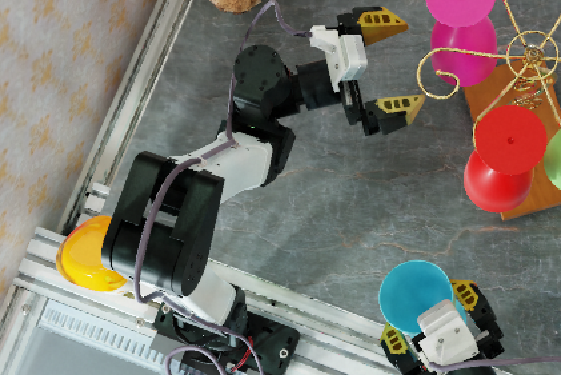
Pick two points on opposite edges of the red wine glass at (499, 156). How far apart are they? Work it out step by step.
Physical span ≈ 6.4 cm
Endpoints: (475, 149), (534, 168)
Span in pixels = √((534 − 475)² + (168 − 149)²) = 62 px
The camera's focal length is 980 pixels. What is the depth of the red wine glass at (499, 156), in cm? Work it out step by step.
Distance = focal length × physical span / span in pixels = 980 × 6.4 / 62 = 101.2 cm
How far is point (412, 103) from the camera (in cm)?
118.2
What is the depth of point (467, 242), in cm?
136.5
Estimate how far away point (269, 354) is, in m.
1.351
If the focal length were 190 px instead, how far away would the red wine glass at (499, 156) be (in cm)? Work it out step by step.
Distance = focal length × physical span / span in pixels = 190 × 6.4 / 62 = 19.6 cm
